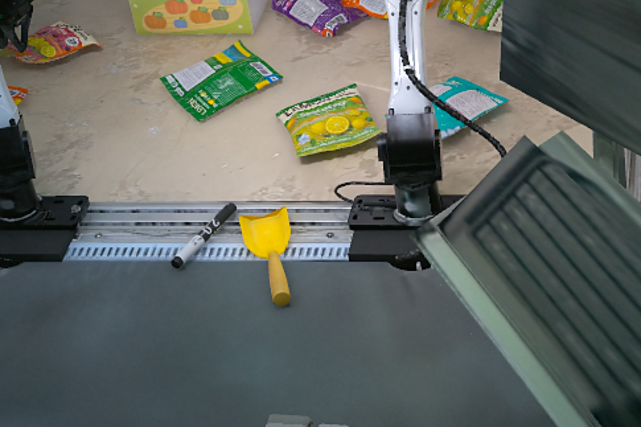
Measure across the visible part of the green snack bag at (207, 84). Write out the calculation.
Physical size ≈ 15.7 cm
Opposite edges: (177, 100), (261, 58)
Size in pixels = √((261 - 177)² + (100 - 58)²) = 94 px
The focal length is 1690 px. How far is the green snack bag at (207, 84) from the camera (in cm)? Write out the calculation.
Distance from the camera = focal length · physical size / size in pixels = 1690 · 15.7 / 94 = 282.3 cm
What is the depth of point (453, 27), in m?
2.831
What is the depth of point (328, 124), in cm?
258.9
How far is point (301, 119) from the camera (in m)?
2.610
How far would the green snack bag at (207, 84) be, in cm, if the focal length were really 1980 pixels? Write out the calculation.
Distance from the camera = focal length · physical size / size in pixels = 1980 · 15.7 / 94 = 330.7 cm
